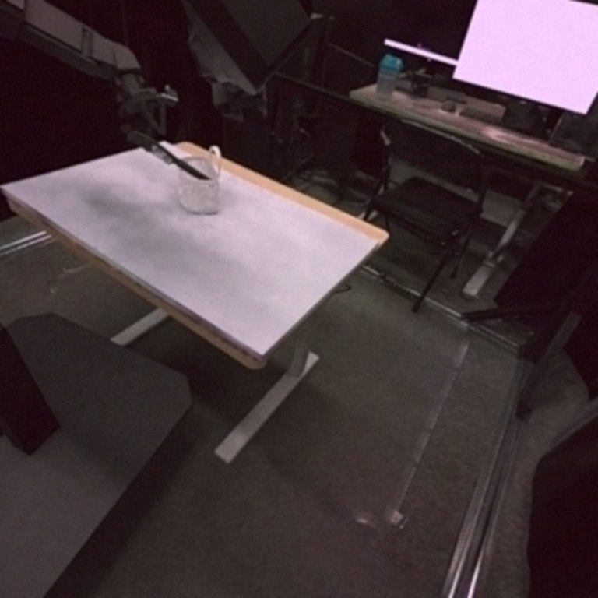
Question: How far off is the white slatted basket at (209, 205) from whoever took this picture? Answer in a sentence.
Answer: The white slatted basket at (209, 205) sits about 99.4 centimetres away.

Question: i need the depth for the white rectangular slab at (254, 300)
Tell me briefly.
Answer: Estimated at 75.3 centimetres.

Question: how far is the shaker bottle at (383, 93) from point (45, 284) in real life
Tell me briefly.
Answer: Roughly 164.8 centimetres in a straight line.

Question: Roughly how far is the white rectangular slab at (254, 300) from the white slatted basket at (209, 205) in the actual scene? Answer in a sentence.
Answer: It comes to 37.5 centimetres.

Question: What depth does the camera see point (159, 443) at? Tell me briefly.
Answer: 91.1 centimetres, roughly.

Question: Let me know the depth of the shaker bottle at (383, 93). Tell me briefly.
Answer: Roughly 166.2 centimetres.

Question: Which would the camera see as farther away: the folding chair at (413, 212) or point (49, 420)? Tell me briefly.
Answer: The folding chair at (413, 212), I'd say.

